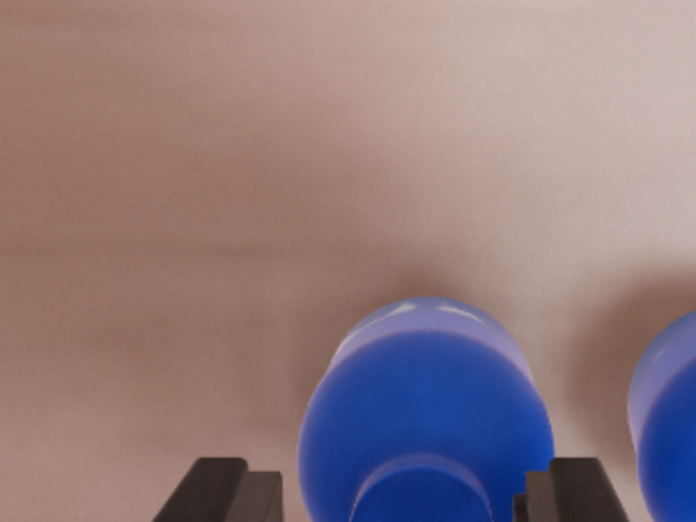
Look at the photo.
From the camera's point of view, is pixel (233, 504) or pixel (648, 449) farther away?
a. pixel (648, 449)
b. pixel (233, 504)
Answer: a
Between pixel (400, 477) and pixel (481, 490), how far is it?
Answer: 8 mm
how much behind pixel (481, 490) is pixel (662, 375)
Answer: 21 mm
Let me check the distance from pixel (662, 375) to pixel (648, 449).
Answer: 10 mm
What is the distance between the camera and pixel (400, 477)?
a. 243 mm
b. 125 mm
c. 64 mm
d. 33 mm
Answer: b
is the camera less than 200 mm away from pixel (334, 454)
a. Yes
b. No
Answer: a
